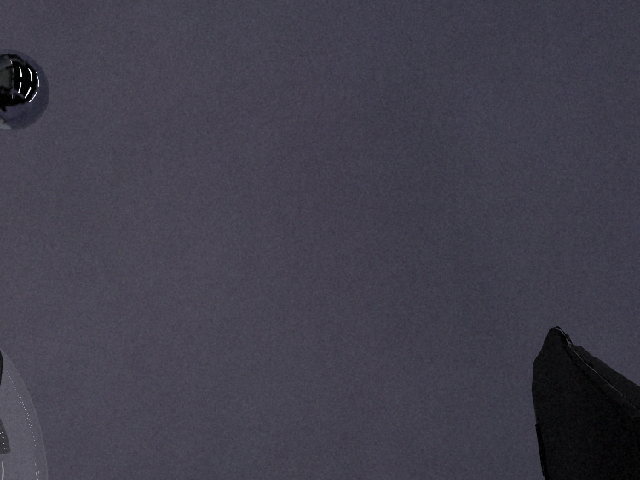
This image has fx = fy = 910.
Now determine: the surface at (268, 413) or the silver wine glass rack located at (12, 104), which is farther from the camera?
Comparing the surface at (268, 413) with the silver wine glass rack located at (12, 104), the object at greater depth is the surface at (268, 413).
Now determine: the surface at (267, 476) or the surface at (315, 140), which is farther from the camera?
Comparing the surface at (267, 476) with the surface at (315, 140), the object at greater depth is the surface at (315, 140).
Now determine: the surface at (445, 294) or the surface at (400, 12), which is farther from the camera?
Comparing the surface at (445, 294) with the surface at (400, 12), the object at greater depth is the surface at (400, 12).
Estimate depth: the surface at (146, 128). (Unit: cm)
From where the picture was taken, the surface at (146, 128) is about 61.4 cm away.
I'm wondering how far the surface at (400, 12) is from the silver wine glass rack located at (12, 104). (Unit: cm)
The actual distance between the silver wine glass rack located at (12, 104) and the surface at (400, 12) is close to 47.0 cm.
